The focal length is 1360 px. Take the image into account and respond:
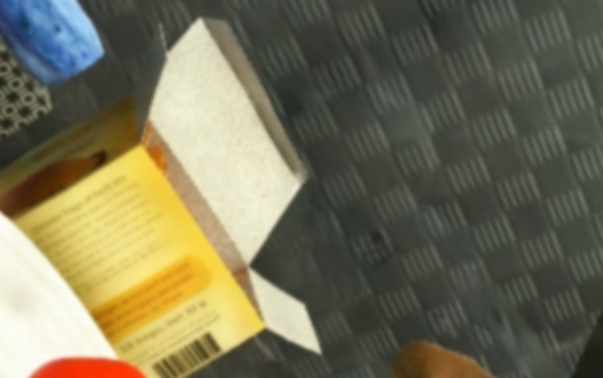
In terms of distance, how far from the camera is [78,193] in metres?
0.594

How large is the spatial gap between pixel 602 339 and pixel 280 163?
45.5 cm

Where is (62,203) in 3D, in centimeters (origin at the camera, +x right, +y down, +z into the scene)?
(-10.3, 0.6, 59.4)

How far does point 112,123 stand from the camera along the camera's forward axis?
632mm

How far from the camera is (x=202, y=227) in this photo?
687 mm

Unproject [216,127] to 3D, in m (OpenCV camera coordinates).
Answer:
(-0.043, -0.031, 0.696)

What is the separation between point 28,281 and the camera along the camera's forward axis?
22.38 inches

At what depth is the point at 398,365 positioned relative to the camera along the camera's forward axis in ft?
2.229

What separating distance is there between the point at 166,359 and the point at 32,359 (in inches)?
3.35

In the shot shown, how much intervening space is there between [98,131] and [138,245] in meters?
0.061

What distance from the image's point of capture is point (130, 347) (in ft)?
2.057

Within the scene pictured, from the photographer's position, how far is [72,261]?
1.987 ft

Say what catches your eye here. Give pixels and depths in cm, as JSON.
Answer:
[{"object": "yellow open box", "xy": [168, 279], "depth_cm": 61.7}]

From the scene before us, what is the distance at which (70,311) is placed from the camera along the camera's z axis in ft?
1.921
